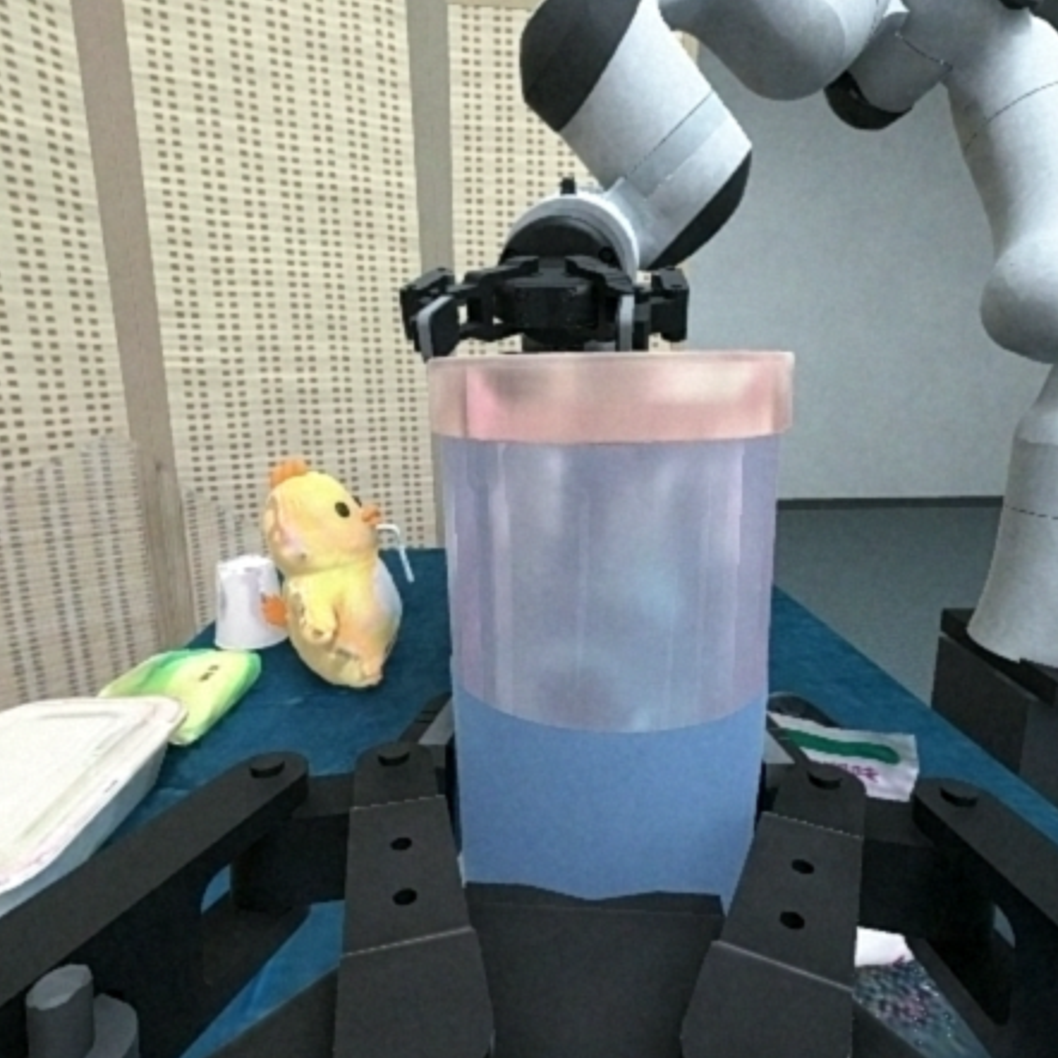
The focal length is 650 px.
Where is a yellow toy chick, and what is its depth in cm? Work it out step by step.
Pixel: (321, 616)
Edges: (329, 681), (334, 478)
Apparent size = sqrt((334 - 329)**2 + (681 - 478)**2) = 203 px
Real size ~ 18.2 cm
Depth = focal length * real size / apparent size = 650 * 18.2 / 203 = 58.3 cm
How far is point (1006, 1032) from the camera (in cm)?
8.0
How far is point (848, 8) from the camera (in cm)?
52.1
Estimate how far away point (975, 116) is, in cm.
63.1
